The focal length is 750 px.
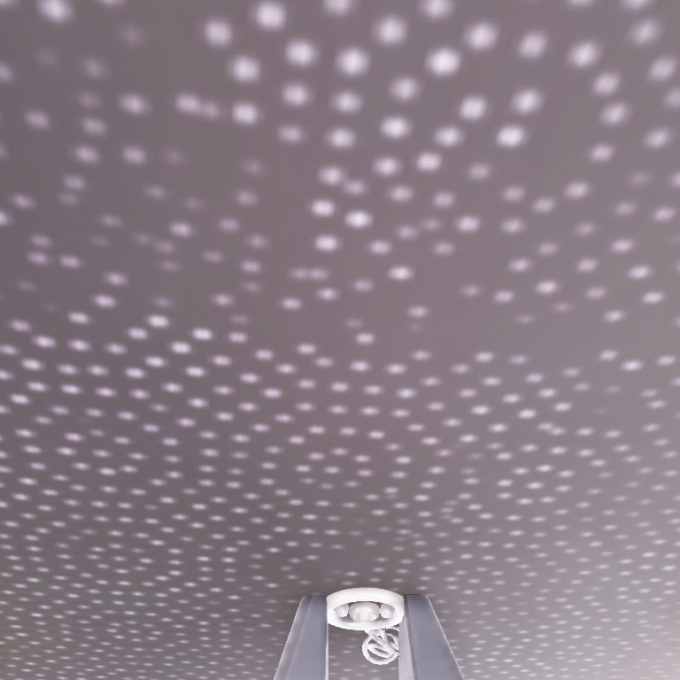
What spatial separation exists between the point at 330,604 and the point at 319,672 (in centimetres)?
1.3

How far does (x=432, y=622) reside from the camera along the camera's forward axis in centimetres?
9.8

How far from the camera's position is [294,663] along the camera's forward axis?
91 mm

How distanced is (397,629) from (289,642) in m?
0.022

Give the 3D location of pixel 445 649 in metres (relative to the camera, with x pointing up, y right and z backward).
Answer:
(-0.038, 0.013, -0.093)

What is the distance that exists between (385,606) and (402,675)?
0.035ft

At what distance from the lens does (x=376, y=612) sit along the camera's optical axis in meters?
0.104

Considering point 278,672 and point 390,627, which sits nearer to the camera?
point 278,672

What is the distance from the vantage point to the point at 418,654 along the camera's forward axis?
0.092 metres

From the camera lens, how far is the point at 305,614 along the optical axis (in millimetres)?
100

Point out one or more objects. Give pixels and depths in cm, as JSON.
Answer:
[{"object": "small silver round charm", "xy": [362, 610], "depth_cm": 10.3}]

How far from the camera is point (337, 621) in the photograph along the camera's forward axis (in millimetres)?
107

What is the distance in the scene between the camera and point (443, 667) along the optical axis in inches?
3.55

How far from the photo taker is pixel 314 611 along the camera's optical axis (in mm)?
100

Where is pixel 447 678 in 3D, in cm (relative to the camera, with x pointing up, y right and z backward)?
(-4.0, 1.3, -8.8)
